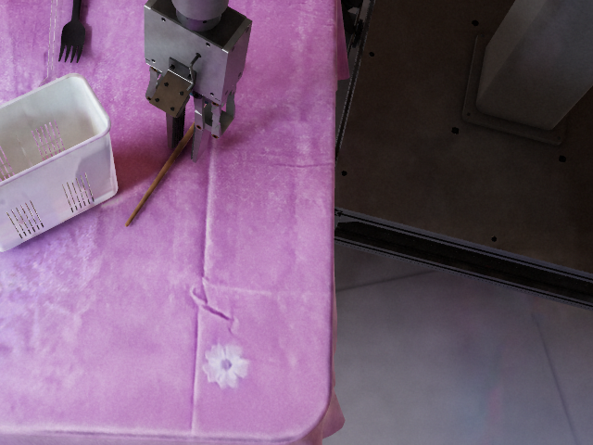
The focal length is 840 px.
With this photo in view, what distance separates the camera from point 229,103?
0.811 meters

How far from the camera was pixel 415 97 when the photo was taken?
1440 mm

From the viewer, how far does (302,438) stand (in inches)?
32.82

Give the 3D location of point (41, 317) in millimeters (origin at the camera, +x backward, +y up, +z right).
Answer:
(-837, -94, -254)

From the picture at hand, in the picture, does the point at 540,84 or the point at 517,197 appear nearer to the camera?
the point at 540,84

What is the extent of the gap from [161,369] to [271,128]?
29.0cm

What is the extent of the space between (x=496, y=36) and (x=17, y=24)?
0.805m

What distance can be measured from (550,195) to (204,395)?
802mm

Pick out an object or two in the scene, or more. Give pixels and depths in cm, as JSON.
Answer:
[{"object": "clear plastic spoon", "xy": [54, 23], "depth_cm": 93.9}, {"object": "chopstick", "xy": [167, 166], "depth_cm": 90.1}, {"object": "white plastic utensil holder", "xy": [87, 146], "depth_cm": 74.4}]

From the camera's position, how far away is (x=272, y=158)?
92.6cm

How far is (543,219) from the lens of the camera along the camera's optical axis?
1.393 metres

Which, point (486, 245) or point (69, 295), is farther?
point (486, 245)

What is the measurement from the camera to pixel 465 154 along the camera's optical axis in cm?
141.6

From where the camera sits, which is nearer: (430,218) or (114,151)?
(114,151)

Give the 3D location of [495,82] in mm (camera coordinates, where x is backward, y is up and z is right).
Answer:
(-1350, 222, 317)

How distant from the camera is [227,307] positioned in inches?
34.02

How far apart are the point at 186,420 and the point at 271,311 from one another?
0.137 meters

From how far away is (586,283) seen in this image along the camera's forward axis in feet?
5.061
